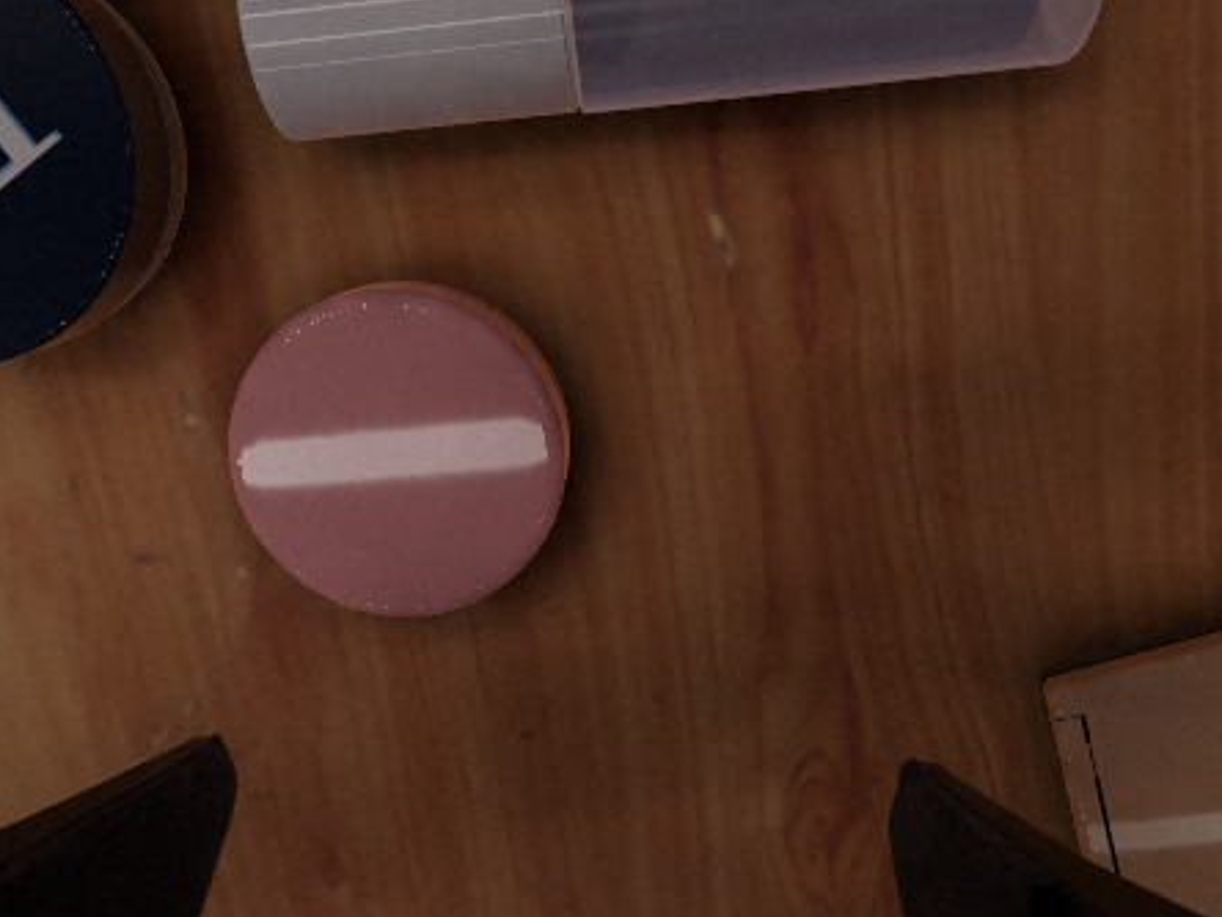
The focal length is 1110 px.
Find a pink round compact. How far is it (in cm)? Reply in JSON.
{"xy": [425, 483], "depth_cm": 18.0}
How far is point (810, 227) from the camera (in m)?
0.186
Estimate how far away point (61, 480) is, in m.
0.201
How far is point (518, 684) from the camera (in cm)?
21.1
